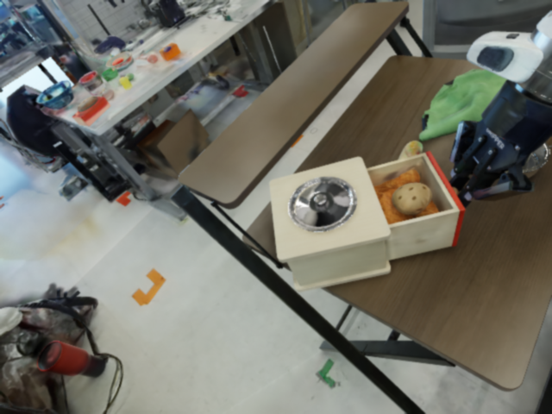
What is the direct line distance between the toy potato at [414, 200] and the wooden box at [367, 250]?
9.3 centimeters
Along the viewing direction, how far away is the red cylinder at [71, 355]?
117.1 centimeters
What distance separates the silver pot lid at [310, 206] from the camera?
46.2 centimeters
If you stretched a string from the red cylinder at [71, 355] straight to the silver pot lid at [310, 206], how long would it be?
118.7 centimeters
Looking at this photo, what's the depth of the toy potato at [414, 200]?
44.3 centimeters
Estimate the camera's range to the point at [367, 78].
201.3 centimeters
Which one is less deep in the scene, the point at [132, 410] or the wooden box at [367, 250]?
the wooden box at [367, 250]
